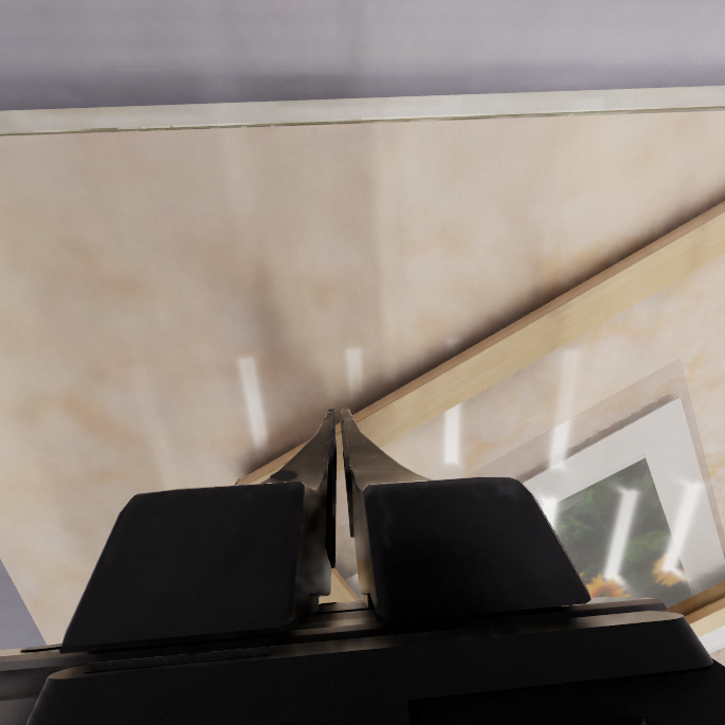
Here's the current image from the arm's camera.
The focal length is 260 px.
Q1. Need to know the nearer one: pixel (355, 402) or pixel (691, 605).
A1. Pixel (355, 402)

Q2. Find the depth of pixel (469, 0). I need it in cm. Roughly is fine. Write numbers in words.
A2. Fourteen centimetres

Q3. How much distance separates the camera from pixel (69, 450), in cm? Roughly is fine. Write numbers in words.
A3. Seventeen centimetres

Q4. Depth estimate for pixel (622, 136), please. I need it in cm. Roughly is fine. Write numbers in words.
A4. Seventeen centimetres

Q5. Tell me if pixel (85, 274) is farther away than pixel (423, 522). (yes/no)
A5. Yes

